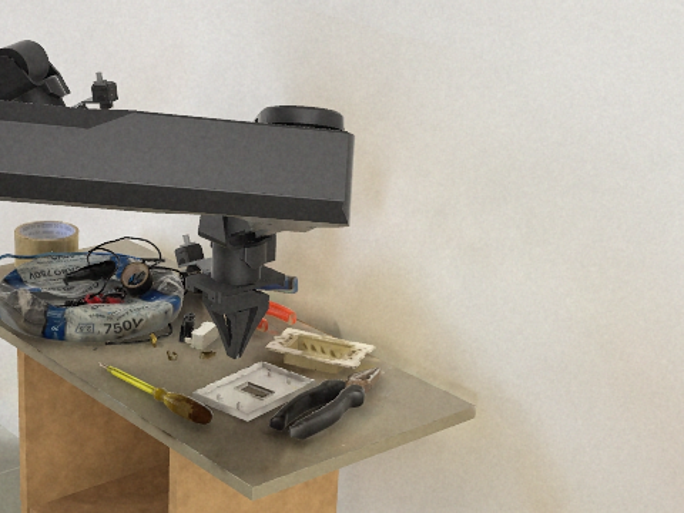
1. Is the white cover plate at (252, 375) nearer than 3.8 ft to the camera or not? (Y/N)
N.
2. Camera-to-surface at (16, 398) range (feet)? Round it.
9 ft.
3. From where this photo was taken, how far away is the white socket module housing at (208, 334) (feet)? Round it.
6 ft.
